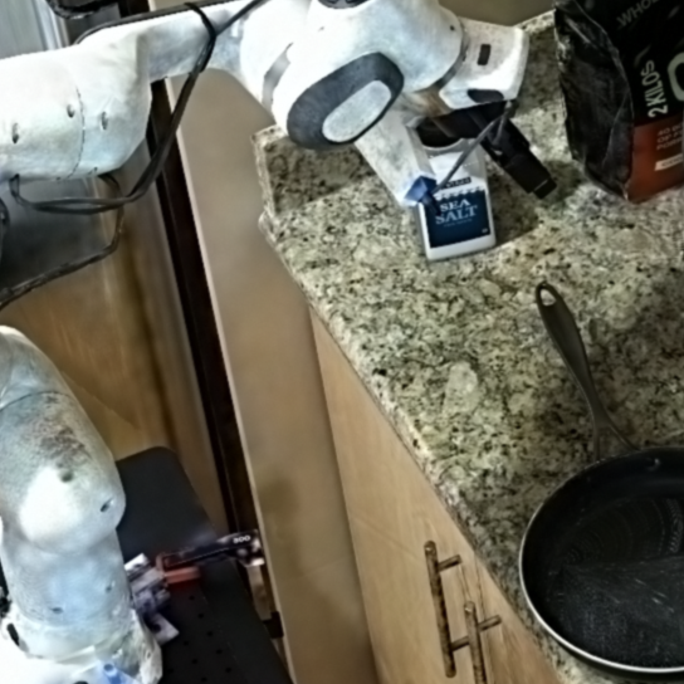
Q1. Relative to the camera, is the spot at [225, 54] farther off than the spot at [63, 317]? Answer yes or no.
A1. No

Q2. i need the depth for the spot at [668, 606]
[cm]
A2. Roughly 417 centimeters

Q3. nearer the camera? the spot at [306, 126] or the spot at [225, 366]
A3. The spot at [306, 126]

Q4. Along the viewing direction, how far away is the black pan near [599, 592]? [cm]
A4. Roughly 419 centimeters

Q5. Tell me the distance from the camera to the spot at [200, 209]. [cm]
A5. Roughly 456 centimeters

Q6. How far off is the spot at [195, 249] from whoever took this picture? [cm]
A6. Roughly 464 centimeters

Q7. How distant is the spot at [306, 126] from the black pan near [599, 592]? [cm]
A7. Roughly 59 centimeters

